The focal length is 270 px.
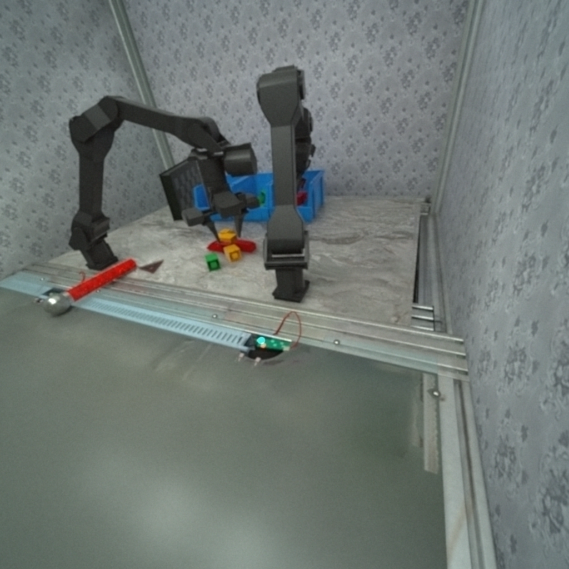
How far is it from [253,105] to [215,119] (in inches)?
7.58

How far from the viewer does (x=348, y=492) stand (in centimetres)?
27.2

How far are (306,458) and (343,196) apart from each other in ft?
3.275

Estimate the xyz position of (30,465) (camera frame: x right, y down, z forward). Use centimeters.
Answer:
(-31.8, 22.6, 33.3)

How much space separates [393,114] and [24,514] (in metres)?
1.210

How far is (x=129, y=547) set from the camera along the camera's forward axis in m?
0.257

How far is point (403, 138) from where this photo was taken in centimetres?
92.1

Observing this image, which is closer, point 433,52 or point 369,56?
point 433,52

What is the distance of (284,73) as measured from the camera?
1.473 feet

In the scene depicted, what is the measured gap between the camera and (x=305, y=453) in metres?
0.307

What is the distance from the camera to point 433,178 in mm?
951

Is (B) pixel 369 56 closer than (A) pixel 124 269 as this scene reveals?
No

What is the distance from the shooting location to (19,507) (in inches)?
11.66

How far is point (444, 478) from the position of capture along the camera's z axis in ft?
0.907

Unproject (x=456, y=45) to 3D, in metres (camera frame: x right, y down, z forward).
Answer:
(0.487, -0.676, 0.754)

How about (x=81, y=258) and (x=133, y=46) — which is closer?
(x=81, y=258)

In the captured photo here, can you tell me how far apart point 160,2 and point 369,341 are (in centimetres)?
138.8
